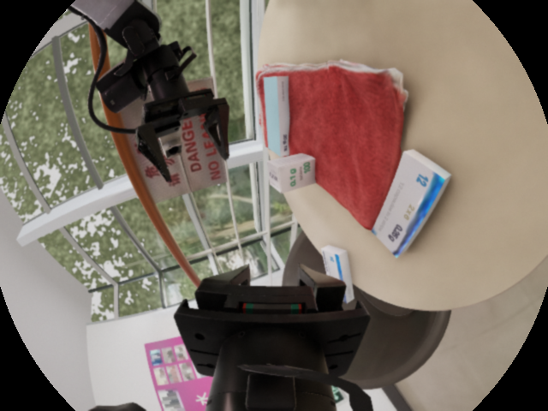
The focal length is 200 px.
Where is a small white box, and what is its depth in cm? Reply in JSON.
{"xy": [288, 175], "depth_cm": 28.7}
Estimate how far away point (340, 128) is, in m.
0.23
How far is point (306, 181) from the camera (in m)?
0.31
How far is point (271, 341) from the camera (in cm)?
7.1
